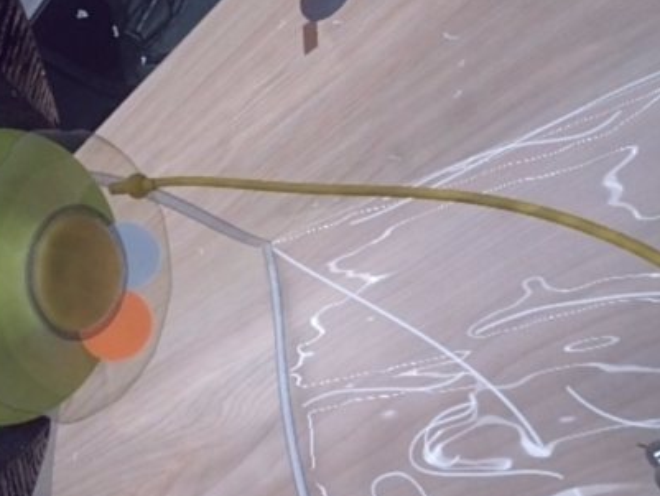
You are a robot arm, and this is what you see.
**Camera-to-yellow-green cat toy at [38, 317] range (cm)? Round it.**
14

**Where along the depth axis is the spot at pixel [17, 81], counting from the camera (cm)? Round it.**
14

**Which is nearer in depth, the spot at pixel [4, 32] or the spot at pixel [5, 129]?**
spot at pixel [4, 32]

